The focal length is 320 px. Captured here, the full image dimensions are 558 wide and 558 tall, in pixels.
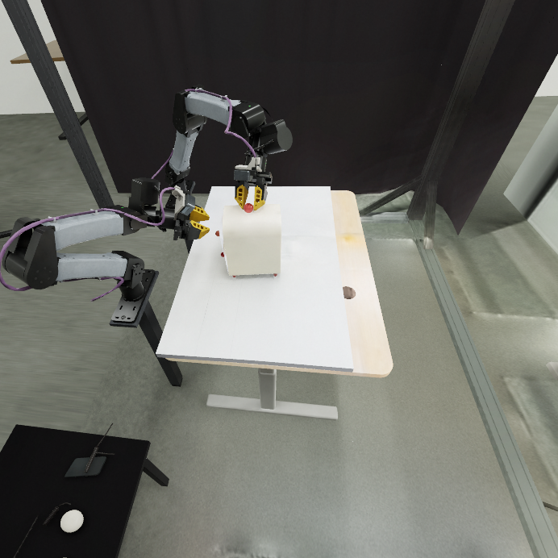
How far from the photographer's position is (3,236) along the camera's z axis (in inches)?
73.32

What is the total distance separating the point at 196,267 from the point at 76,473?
0.663 meters

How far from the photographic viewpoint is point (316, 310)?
0.919 m

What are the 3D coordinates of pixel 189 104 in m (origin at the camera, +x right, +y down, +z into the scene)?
(-0.260, -0.506, 0.880)

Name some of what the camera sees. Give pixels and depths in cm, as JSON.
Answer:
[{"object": "cream container", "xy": [255, 241], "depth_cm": 87.3}]

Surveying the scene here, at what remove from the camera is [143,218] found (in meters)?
0.786

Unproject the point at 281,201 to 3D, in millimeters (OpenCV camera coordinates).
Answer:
(2, -310, 1270)

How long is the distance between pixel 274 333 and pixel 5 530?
833mm

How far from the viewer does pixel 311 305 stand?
0.932m

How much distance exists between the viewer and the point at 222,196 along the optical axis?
1297mm

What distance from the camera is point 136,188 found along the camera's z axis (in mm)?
774

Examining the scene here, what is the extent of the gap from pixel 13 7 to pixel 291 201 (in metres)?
1.510

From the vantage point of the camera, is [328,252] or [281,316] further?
[328,252]

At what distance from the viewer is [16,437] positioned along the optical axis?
34.15 inches

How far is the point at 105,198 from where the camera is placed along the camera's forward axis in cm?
198.6

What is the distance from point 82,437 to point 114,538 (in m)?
0.276

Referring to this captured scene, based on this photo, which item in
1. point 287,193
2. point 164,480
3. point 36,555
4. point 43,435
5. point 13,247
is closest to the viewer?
point 13,247

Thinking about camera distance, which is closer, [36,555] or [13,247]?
[13,247]
